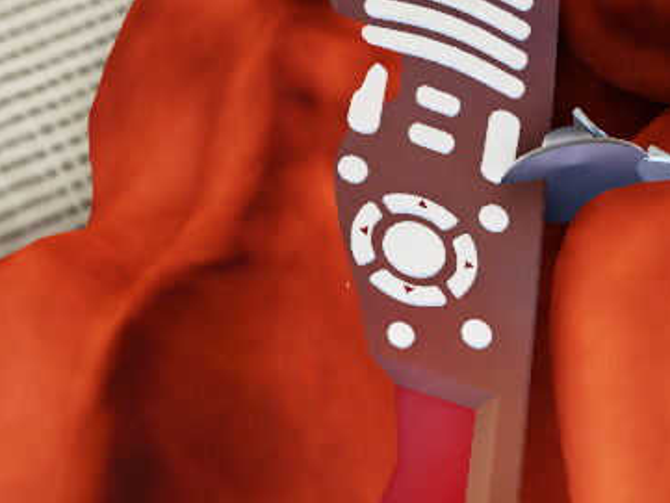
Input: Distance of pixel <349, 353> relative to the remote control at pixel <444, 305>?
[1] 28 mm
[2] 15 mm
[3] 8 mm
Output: [1] 28 mm
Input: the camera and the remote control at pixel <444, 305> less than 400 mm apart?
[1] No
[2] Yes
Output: [1] No
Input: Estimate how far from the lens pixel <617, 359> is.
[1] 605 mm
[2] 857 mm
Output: [1] 605 mm
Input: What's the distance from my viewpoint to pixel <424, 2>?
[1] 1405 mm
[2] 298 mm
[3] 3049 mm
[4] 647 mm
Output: [4] 647 mm
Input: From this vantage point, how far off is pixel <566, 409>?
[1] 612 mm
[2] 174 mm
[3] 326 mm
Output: [1] 612 mm
